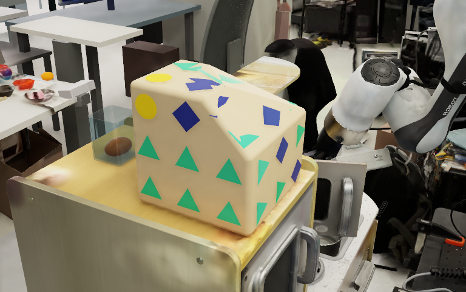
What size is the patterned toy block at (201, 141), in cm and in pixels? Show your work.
Real size ≈ 25.6 cm
Edge pixels: (133, 118), (300, 174)
Apparent size = sqrt((300 - 133)^2 + (174 - 118)^2) = 176 px
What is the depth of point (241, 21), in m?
2.796
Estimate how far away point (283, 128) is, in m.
0.678
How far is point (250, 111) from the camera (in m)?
0.650
